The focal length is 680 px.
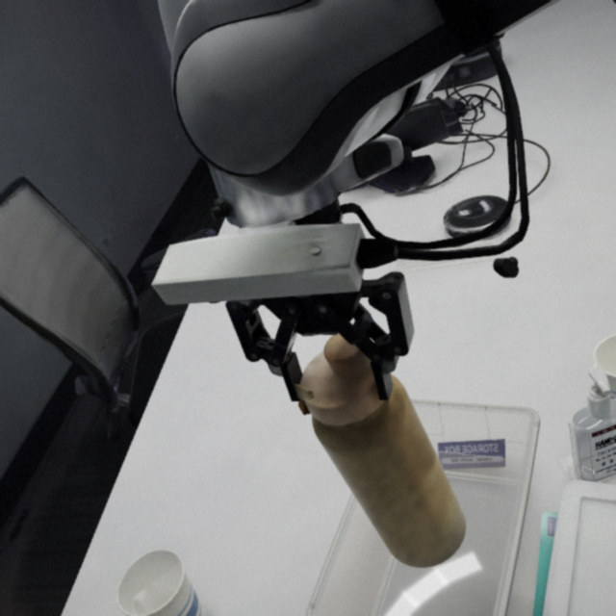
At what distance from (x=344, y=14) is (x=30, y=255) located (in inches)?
62.59

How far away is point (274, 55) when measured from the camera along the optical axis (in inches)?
10.88

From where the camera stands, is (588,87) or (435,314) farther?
(588,87)

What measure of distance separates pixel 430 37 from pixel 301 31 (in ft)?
0.171

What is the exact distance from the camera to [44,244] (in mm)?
1755

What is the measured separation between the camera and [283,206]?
0.438 m

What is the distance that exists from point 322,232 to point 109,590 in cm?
77.0

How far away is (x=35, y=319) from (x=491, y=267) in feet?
3.193

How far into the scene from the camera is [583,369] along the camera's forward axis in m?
1.022

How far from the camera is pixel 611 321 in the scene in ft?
3.553

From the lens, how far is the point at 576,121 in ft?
5.448

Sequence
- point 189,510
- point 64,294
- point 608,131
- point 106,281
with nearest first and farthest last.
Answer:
1. point 189,510
2. point 608,131
3. point 64,294
4. point 106,281

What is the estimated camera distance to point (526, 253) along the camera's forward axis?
4.246 ft

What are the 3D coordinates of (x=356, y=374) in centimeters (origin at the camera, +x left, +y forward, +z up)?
(-3.9, 54.5, -5.4)

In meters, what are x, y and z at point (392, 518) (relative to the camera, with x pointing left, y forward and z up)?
(-0.077, 0.622, -0.193)

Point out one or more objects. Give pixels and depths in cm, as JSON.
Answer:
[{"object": "book", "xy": [549, 521], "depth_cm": 79.0}, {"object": "yellow flask", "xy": [408, 501], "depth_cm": 60.7}]

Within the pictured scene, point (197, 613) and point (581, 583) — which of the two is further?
point (197, 613)

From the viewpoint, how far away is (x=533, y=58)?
6.796 ft
